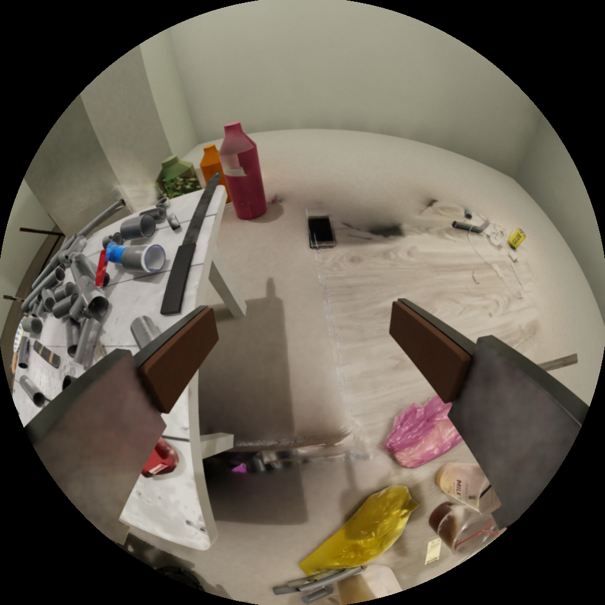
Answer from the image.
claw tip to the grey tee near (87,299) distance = 27.8 cm.
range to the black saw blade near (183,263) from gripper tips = 19.5 cm.
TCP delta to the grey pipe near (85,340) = 25.9 cm left, then 5.7 cm down, then 5.7 cm forward.
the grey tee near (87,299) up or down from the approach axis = Down.
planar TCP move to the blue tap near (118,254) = 24.7 cm left, then 3.3 cm up.
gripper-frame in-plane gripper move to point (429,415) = 26.6 cm right, then 29.6 cm down.
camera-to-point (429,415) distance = 34.0 cm.
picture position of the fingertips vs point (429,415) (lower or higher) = Higher.
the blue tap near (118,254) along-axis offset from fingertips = 13.7 cm.
